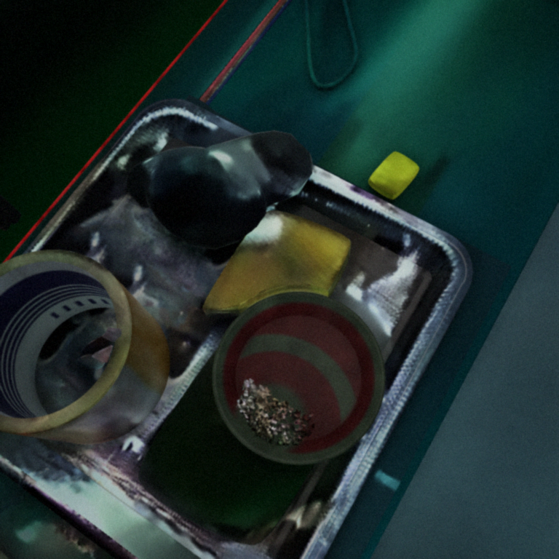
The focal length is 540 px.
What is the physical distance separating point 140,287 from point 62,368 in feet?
0.217

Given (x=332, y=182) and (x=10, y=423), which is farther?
(x=332, y=182)

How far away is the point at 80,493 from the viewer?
29.1cm

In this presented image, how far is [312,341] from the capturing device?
31.8 cm

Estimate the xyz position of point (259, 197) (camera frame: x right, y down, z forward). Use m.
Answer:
(-0.012, -0.049, 0.325)

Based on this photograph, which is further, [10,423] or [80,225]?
[80,225]

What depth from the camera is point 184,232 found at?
1.073 ft

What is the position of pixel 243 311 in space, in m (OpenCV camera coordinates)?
(-0.022, 0.019, 0.327)

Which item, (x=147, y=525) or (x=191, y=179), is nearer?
(x=147, y=525)

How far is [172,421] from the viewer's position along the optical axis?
0.307 m

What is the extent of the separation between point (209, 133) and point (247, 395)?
175 mm

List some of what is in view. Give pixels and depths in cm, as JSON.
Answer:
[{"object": "roll", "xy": [25, 293], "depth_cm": 28.7}, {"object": "round tin", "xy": [326, 382], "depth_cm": 30.9}, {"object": "thin curved wire", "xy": [309, 52], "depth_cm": 40.2}]

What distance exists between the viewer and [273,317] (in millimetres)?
323

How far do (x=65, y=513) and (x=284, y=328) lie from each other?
0.152 metres

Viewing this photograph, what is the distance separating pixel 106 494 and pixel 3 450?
61 mm

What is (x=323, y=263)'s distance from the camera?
1.052 ft

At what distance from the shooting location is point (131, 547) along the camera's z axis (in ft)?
0.904

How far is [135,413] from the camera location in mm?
292
